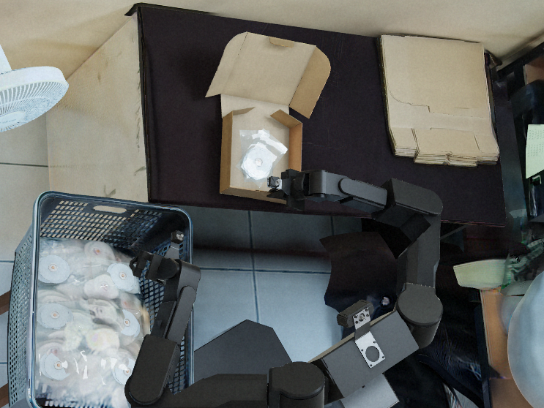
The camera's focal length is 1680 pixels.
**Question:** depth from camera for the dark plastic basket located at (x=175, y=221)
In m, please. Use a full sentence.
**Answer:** From the viewpoint of this photo, the dark plastic basket located at (x=175, y=221) is 4.43 meters away.

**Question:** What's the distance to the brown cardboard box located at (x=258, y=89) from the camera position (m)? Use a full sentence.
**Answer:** From the viewpoint of this photo, the brown cardboard box located at (x=258, y=89) is 4.56 meters away.

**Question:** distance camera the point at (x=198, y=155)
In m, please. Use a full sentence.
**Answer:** The camera sees the point at (x=198, y=155) at a depth of 4.47 meters.

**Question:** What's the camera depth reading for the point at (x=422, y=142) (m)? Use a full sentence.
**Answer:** The distance from the camera to the point at (x=422, y=142) comes out to 4.78 meters.

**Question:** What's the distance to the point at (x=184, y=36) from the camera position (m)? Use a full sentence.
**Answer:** The camera depth at the point at (x=184, y=36) is 4.56 meters.

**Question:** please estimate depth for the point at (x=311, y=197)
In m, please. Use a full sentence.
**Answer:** Measured from the camera, the point at (x=311, y=197) is 4.33 meters away.

